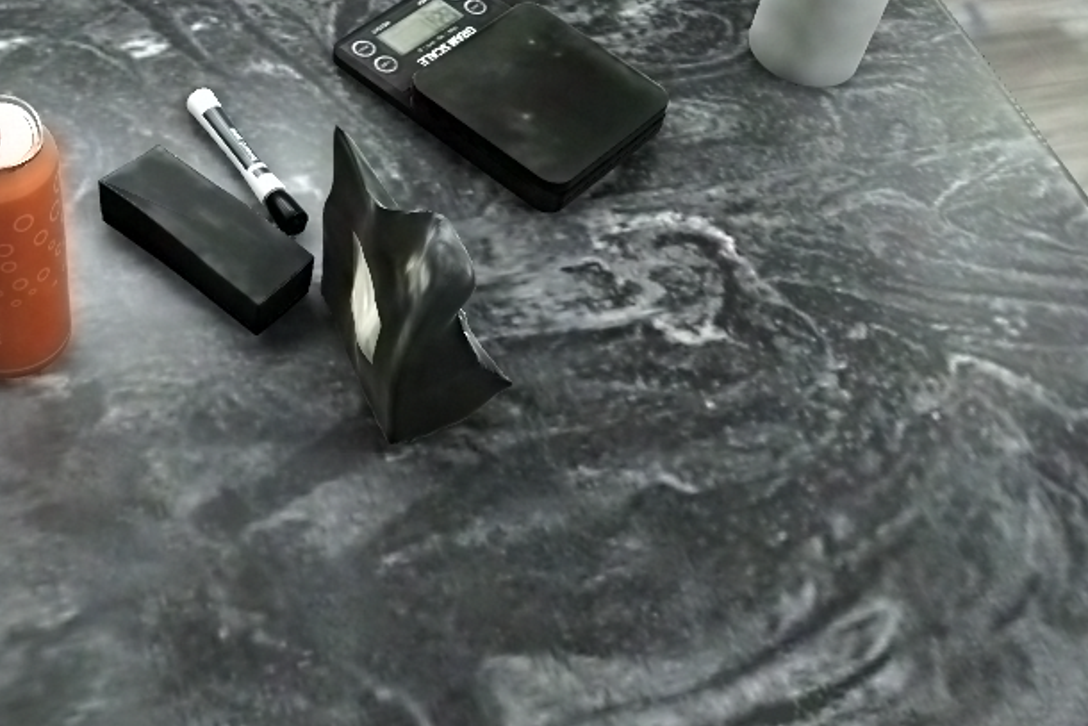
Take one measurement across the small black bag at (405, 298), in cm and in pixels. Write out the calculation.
Actual size: about 16.9 cm
Edges: (333, 128), (457, 422)
Apparent size = sqrt((457 - 333)^2 + (422 - 128)^2) = 319 px
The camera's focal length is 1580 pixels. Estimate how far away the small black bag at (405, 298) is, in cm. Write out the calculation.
Depth = focal length * actual size / apparent size = 1580 * 16.9 / 319 = 83.7 cm
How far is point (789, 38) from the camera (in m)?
1.07
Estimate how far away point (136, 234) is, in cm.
91.0
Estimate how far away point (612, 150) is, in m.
0.99
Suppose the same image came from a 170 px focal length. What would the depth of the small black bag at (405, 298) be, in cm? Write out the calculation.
Depth = focal length * actual size / apparent size = 170 * 16.9 / 319 = 9.0 cm
